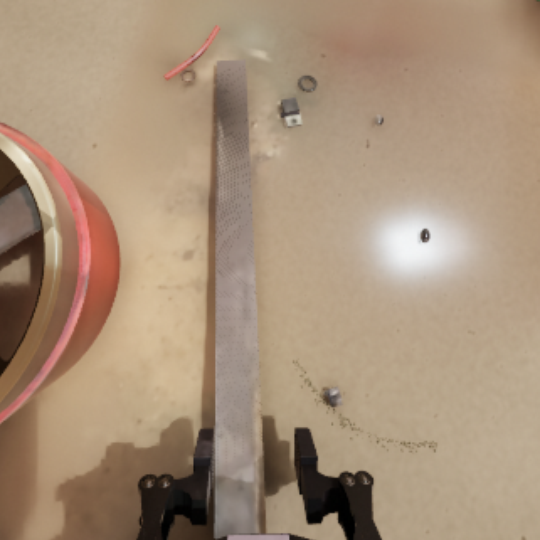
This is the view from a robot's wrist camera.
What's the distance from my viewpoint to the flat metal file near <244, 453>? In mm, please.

209 mm from the camera.

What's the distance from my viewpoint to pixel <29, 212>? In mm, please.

155 mm from the camera.

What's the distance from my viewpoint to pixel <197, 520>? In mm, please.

170 mm from the camera.

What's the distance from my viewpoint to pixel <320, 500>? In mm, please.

171 mm from the camera.

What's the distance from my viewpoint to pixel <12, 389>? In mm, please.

143 mm from the camera.

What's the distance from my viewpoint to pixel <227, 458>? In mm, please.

208 mm from the camera.

